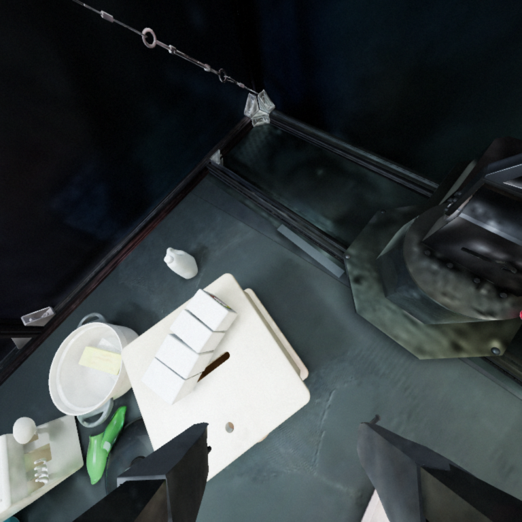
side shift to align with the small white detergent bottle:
5.2 inches to the left
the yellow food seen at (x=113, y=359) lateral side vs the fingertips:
Left
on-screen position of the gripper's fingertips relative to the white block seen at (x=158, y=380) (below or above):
Below
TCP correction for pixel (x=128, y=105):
7.6 inches to the left and 12.1 inches up
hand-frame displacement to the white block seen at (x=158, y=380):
3.8 inches to the left, 1.0 inches down and 4.1 inches forward
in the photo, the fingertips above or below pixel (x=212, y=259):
Below
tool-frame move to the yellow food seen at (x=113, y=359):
8.8 inches to the left, 2.0 inches down and 9.2 inches forward
